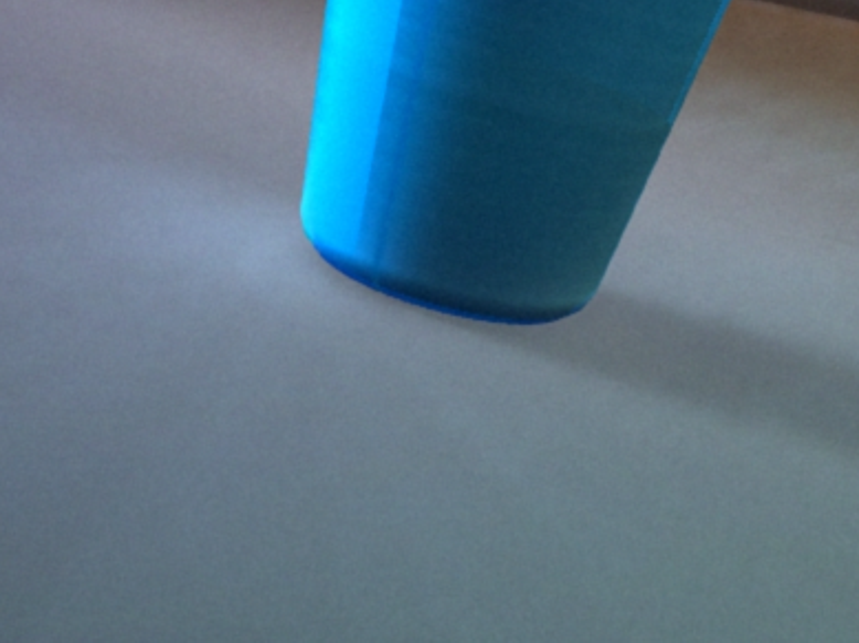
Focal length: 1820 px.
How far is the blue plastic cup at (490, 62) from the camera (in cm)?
30.7
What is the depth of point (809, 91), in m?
0.76
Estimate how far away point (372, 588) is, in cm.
20.4
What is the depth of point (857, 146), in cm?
64.8
